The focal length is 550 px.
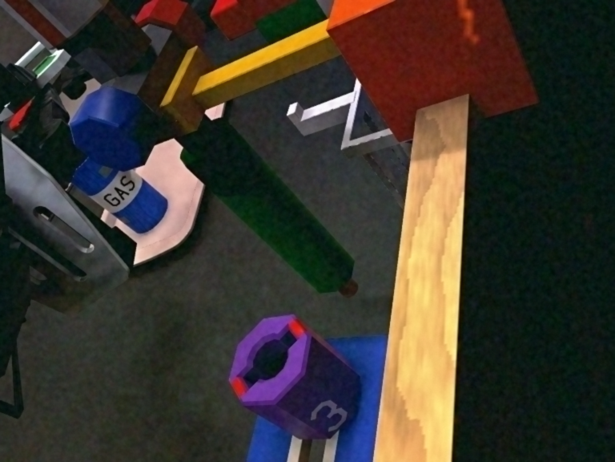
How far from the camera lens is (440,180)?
0.10 meters

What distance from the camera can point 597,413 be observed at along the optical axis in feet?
0.59

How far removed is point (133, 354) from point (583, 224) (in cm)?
33.6

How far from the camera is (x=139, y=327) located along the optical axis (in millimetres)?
445

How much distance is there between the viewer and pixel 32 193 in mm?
229

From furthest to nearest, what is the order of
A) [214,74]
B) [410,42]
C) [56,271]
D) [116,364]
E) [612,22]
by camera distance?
1. [116,364]
2. [612,22]
3. [56,271]
4. [214,74]
5. [410,42]

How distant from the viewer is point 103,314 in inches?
19.19

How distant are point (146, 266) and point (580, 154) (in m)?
0.37

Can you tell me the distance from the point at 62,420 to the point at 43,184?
0.905 feet

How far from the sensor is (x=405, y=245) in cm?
10.0

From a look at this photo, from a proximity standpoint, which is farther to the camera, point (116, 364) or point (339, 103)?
point (116, 364)

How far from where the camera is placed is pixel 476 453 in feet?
0.27

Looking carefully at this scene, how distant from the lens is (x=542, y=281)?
142 millimetres

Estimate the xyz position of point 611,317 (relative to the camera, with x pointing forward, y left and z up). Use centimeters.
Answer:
(23.6, -13.1, -3.7)

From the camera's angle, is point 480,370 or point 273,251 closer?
point 480,370

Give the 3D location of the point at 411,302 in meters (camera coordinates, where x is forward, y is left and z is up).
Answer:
(0.092, -0.017, -0.012)

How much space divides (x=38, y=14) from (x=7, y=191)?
0.401 ft

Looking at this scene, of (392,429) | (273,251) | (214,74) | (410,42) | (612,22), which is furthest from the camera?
(273,251)

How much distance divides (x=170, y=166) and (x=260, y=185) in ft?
1.39

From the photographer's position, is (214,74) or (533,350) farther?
(214,74)

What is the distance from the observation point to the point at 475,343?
3.53 inches

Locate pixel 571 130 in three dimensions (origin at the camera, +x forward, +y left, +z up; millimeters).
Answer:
(255, -123, 47)

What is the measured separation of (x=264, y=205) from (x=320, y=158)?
0.27m
